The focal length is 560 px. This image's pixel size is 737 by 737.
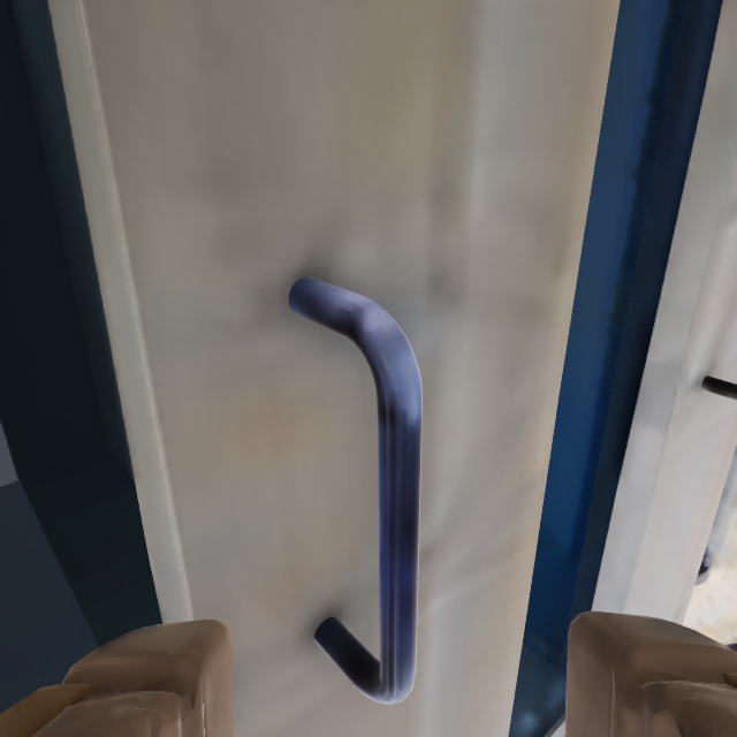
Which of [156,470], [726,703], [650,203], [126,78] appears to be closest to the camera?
[726,703]

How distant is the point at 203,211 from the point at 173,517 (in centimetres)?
5.7

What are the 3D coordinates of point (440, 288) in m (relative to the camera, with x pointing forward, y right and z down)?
(0.138, 0.018, -0.020)

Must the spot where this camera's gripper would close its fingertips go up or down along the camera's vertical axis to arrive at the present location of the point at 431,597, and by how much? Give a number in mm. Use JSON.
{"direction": "down", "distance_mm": 33}

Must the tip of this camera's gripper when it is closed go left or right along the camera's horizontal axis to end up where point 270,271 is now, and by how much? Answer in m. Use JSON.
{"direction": "left", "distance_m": 0.022}

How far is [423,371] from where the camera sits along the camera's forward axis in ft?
0.47

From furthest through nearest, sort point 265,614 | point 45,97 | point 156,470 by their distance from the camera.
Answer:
point 45,97 → point 265,614 → point 156,470

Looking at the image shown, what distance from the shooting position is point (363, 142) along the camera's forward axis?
110mm

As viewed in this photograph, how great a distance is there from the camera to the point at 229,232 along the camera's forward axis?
0.10m

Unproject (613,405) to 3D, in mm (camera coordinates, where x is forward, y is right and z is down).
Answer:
(317, 138, 21)

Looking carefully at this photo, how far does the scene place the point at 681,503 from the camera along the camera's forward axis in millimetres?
341

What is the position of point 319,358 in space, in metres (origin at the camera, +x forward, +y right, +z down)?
(0.119, -0.010, -0.002)

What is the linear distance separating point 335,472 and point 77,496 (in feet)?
1.74

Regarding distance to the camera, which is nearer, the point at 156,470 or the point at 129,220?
the point at 129,220

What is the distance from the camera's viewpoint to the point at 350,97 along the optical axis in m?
0.10

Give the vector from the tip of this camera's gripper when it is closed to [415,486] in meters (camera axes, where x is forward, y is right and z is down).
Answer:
(0.032, 0.005, -0.019)

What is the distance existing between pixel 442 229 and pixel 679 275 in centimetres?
18.1

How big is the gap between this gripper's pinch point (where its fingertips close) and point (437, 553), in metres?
0.11

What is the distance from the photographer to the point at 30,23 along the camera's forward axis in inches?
17.58

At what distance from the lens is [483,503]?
0.18m

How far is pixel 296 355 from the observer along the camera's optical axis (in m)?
0.12

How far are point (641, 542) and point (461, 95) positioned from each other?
0.28 meters

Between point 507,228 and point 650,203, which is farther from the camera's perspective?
point 650,203

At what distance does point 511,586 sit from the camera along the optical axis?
0.22 meters

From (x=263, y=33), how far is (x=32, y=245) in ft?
1.80

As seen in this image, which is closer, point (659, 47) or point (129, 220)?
point (129, 220)

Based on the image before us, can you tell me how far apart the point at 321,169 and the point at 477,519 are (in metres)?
0.13
